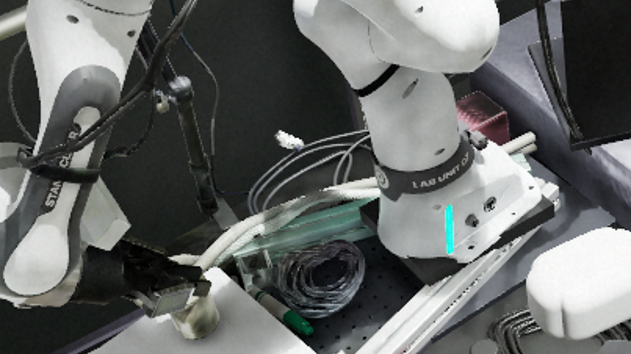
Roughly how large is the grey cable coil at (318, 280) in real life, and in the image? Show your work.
Actual size ≈ 11.8 cm
Edges: (279, 292), (364, 267)
Apparent size = √((364 - 279)² + (292 - 267)²) = 89 px
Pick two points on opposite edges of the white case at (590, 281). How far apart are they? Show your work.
Actual size ≈ 11.7 cm
Edges: (571, 240), (611, 327)
Apparent size = √((611 - 571)² + (327 - 240)²) = 96 px
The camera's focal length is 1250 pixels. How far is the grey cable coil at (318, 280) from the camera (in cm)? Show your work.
Distance from the camera = focal length × actual size / apparent size = 1250 × 11.8 / 89 = 165.7 cm
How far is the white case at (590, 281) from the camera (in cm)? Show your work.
Distance from the camera = focal length × actual size / apparent size = 1250 × 11.7 / 96 = 152.3 cm
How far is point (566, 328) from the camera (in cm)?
152.0
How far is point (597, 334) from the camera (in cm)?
156.5
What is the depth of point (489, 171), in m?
1.608
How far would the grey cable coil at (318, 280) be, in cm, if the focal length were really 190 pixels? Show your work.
Distance from the camera = focal length × actual size / apparent size = 190 × 11.8 / 89 = 25.2 cm
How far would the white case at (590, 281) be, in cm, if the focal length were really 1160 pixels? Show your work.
Distance from the camera = focal length × actual size / apparent size = 1160 × 11.7 / 96 = 141.4 cm
